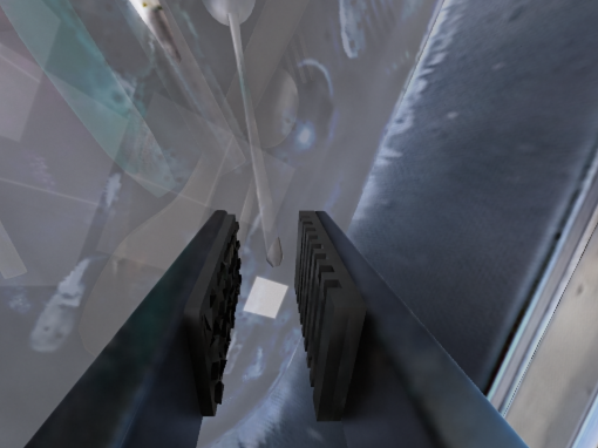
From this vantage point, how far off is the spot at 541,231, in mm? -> Depth: 84 mm.
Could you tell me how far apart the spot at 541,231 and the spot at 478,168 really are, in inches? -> I'd say 1.3 in.
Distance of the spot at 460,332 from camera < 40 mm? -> No
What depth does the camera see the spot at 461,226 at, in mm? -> Roughly 102 mm from the viewpoint.
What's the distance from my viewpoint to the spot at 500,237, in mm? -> 91 mm from the camera.
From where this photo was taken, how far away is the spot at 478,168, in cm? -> It's 10.7 cm away.
